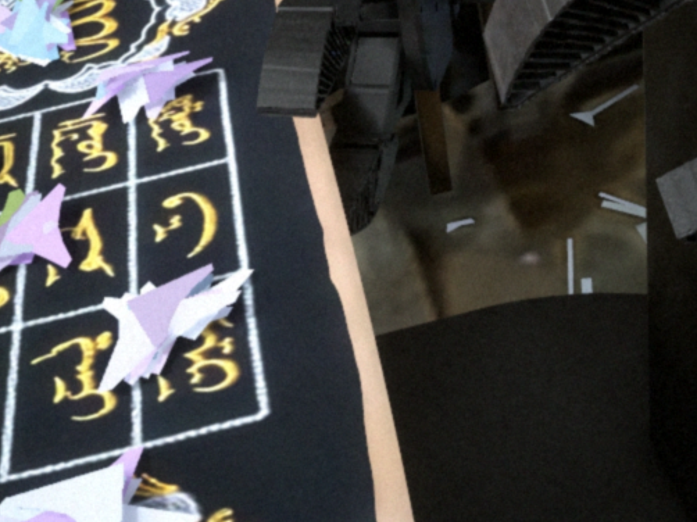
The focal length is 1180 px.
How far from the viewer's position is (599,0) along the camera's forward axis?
0.979 ft

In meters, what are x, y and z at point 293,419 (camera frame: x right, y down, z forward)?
(-0.019, 0.056, 0.415)

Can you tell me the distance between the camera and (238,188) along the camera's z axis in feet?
1.708

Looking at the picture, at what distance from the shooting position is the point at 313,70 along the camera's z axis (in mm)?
496

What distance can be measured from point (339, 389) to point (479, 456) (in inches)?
27.93

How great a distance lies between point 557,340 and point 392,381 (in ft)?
0.567

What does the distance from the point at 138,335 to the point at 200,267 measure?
0.046 meters

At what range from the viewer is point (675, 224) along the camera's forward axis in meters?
0.407

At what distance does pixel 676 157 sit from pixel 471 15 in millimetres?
1276

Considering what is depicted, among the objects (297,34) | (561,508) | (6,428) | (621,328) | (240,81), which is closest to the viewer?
(6,428)

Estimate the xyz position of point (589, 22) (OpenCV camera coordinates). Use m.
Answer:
(0.062, -0.062, 0.304)

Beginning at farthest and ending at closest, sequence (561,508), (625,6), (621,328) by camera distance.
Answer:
(621,328), (561,508), (625,6)

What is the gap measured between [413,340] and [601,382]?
0.202 m

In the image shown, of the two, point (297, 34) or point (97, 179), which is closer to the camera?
point (297, 34)

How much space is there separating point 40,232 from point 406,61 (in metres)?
0.220

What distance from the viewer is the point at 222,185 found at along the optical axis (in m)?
0.524

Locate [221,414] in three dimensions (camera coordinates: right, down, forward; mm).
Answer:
(-46, 55, 423)

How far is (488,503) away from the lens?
1.065 meters

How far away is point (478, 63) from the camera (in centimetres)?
199.6

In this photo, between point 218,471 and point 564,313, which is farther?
point 564,313

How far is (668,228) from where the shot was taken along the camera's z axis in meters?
0.858

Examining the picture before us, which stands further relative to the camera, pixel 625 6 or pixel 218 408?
pixel 218 408

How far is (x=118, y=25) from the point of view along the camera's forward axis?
64.1cm
